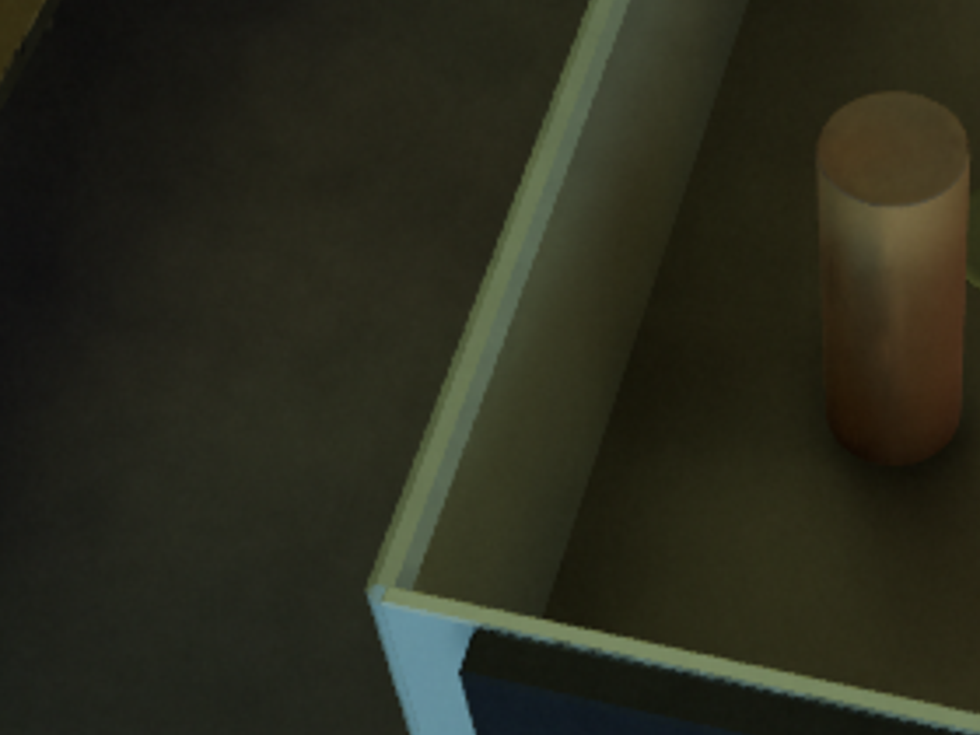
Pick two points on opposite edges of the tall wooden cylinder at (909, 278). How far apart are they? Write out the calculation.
Physical size ~ 2.9 cm
Opposite edges: (819, 278), (965, 278)
Apparent size = 965 - 819 = 146 px
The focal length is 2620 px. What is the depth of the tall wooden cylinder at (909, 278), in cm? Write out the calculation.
Distance from the camera = focal length * physical size / apparent size = 2620 * 2.9 / 146 = 52.0 cm
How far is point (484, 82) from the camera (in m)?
1.243
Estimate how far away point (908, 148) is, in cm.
49.9
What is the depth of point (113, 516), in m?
1.114
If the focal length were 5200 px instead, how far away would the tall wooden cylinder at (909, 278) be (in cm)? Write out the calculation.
Distance from the camera = focal length * physical size / apparent size = 5200 * 2.9 / 146 = 103.3 cm
